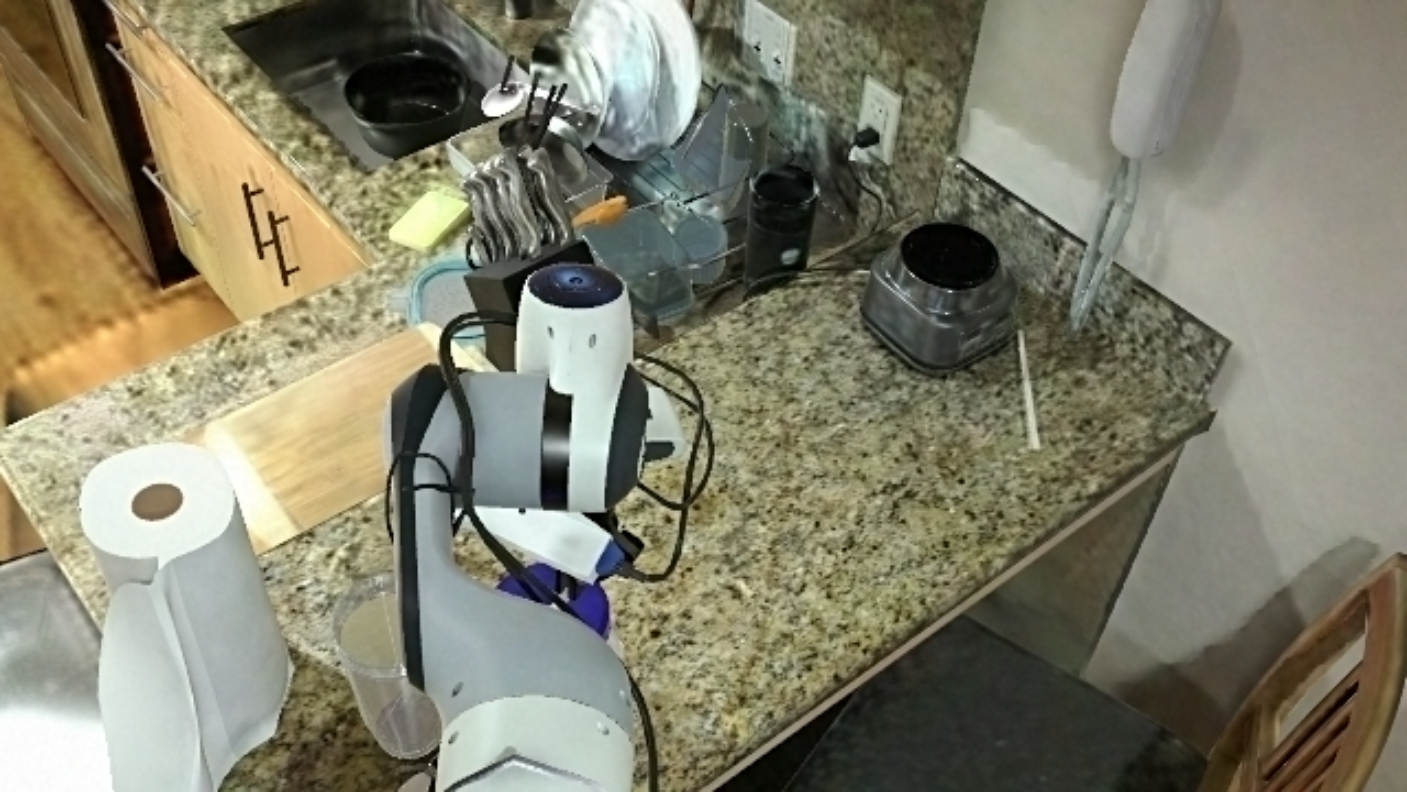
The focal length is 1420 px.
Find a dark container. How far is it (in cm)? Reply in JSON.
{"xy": [926, 304], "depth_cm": 173.2}
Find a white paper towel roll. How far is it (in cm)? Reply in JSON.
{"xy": [179, 702], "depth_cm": 121.8}
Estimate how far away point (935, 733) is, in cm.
179.1
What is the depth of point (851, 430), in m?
1.703
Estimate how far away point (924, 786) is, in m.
1.739
